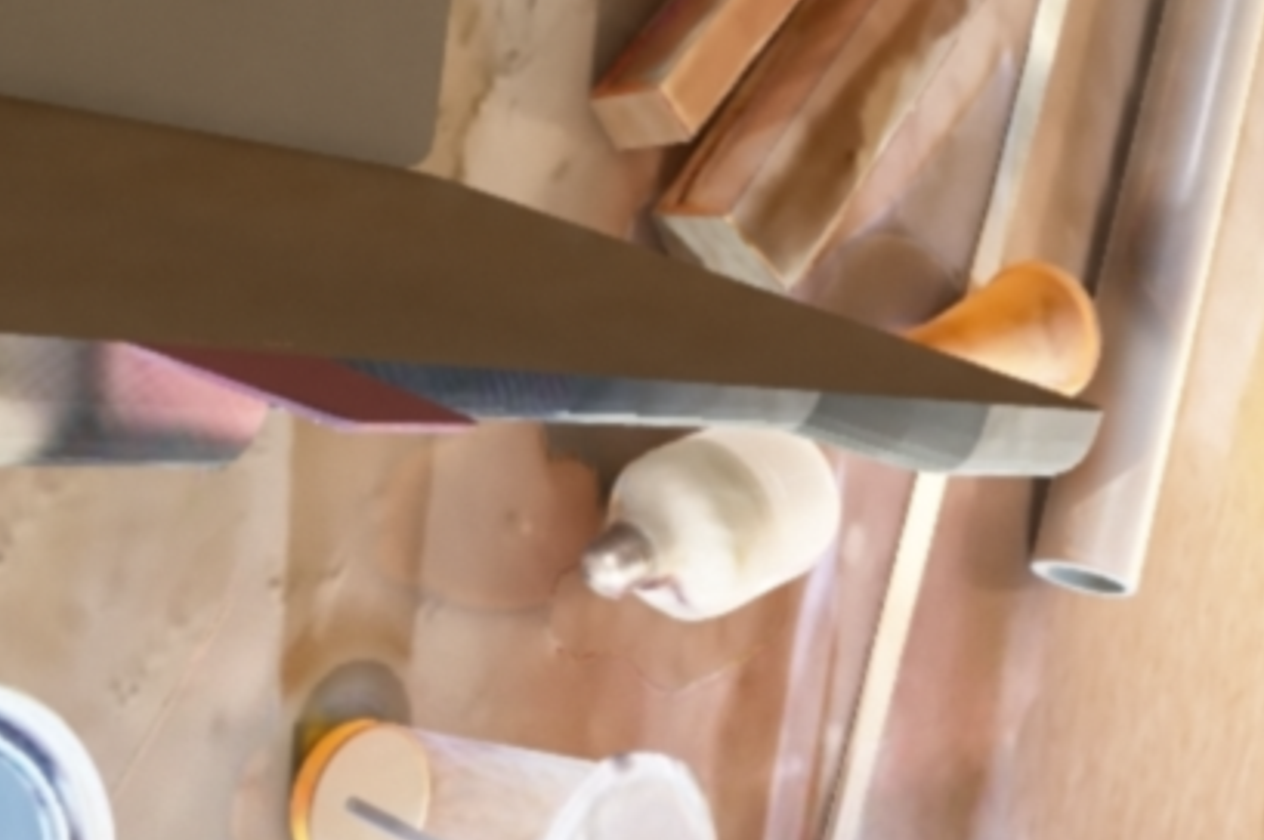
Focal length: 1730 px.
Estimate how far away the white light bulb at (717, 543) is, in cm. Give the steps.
Physical span ~ 7.2 cm
Opposite edges: (668, 445), (746, 601)
Span in the image = sqrt((746 - 668)**2 + (601 - 445)**2) = 174 px
Depth = focal length * physical span / span in the image = 1730 * 7.2 / 174 = 71.6 cm
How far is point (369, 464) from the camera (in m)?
0.65
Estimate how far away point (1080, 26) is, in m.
1.05
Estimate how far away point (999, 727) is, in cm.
102.5
